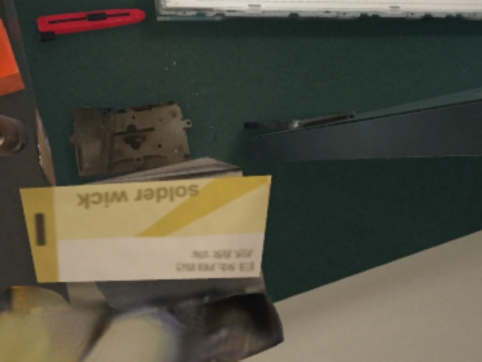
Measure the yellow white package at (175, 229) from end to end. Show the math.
Actual size ≈ 20.8 cm
Edge pixels: (28, 238), (265, 225)
Apparent size = √((265 − 28)² + (238 − 225)²) = 237 px
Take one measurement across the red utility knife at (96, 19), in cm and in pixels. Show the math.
Actual size ≈ 13.1 cm
Edge pixels: (39, 29), (144, 12)
Apparent size = √((144 − 39)² + (29 − 12)²) = 106 px
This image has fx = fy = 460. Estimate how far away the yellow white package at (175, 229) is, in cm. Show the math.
Depth = focal length × actual size / apparent size = 460 × 20.8 / 237 = 40.4 cm
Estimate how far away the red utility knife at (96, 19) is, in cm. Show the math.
Depth = focal length × actual size / apparent size = 460 × 13.1 / 106 = 56.8 cm
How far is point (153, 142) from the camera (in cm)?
55.5
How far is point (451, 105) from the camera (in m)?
0.27
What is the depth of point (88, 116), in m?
0.54
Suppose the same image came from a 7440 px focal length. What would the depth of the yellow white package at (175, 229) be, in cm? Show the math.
Depth = focal length × actual size / apparent size = 7440 × 20.8 / 237 = 653.0 cm
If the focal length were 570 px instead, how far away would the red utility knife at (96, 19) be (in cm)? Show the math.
Depth = focal length × actual size / apparent size = 570 × 13.1 / 106 = 70.4 cm
